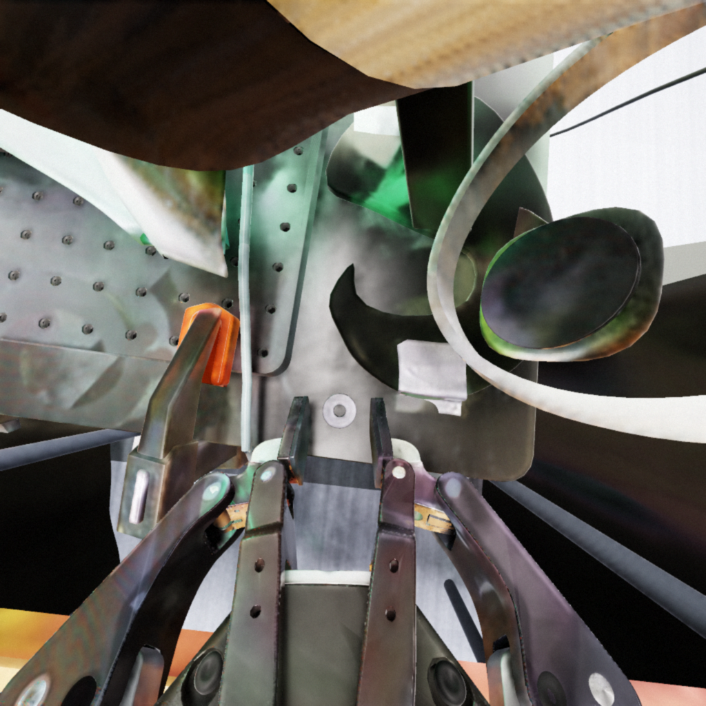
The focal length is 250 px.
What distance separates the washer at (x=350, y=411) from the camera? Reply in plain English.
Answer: Its depth is about 14.6cm.
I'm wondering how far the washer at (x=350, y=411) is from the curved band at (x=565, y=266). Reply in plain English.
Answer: ~11.4cm
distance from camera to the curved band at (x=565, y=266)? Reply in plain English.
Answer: It's about 8.1cm away.
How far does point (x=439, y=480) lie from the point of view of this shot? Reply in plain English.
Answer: Approximately 9.2cm.
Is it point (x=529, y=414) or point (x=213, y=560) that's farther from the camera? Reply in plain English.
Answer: Point (x=529, y=414).
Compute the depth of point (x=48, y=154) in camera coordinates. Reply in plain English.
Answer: 8.8cm or so.
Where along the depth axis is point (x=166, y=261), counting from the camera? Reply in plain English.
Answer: About 14.8cm from the camera.
